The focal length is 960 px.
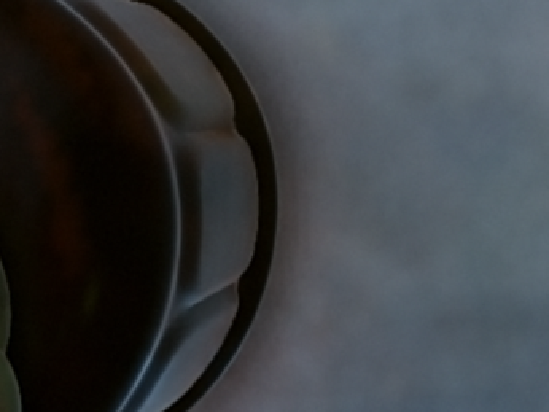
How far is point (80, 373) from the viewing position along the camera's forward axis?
0.074 m

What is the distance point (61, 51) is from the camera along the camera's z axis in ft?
0.242

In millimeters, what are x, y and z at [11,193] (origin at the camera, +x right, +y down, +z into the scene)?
(-19, -1, 72)

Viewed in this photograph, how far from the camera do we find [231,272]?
3.91 inches

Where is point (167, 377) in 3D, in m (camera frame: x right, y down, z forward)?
(-0.010, 0.016, 0.089)

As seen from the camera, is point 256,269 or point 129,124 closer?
point 129,124

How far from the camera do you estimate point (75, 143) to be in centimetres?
7.2

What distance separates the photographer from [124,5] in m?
0.095

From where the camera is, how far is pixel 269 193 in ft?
0.369

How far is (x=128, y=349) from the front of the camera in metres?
0.076

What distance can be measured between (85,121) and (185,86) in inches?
0.73

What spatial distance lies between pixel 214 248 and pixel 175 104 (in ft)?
0.045

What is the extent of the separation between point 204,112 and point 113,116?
0.020 meters

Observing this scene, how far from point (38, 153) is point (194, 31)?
4.4cm

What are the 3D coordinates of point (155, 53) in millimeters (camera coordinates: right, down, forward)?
(-10, -13, 87)

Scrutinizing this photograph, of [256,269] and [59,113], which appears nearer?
[59,113]

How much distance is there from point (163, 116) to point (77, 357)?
0.070 ft

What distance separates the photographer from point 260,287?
0.114 m

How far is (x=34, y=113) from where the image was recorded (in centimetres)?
7.2
